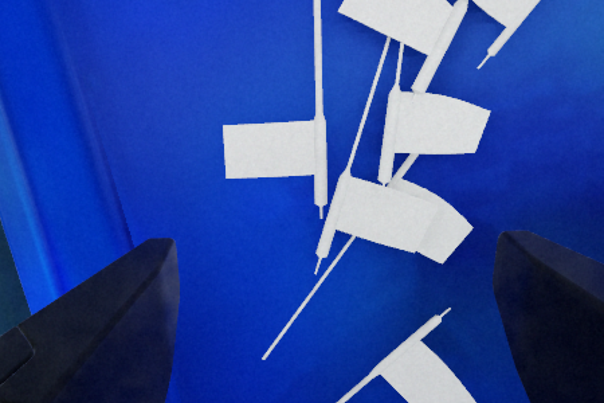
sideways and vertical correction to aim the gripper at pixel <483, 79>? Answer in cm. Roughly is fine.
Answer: The move is 5 cm right and 0 cm up.
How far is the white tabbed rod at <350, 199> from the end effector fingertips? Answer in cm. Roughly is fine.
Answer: 10 cm, roughly.
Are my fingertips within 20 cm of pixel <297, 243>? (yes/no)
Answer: Yes.
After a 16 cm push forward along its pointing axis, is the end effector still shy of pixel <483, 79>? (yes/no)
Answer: No.
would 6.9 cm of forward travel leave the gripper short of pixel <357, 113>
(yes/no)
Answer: Yes.
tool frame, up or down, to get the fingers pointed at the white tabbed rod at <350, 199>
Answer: To aim directly at the white tabbed rod at <350, 199>, the end effector must shift, in its own frame, down.
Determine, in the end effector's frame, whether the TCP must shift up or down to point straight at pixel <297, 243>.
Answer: For pointing at pixel <297, 243>, the required vertical shift in the gripper's frame is down.
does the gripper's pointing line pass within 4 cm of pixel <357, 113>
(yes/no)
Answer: Yes.
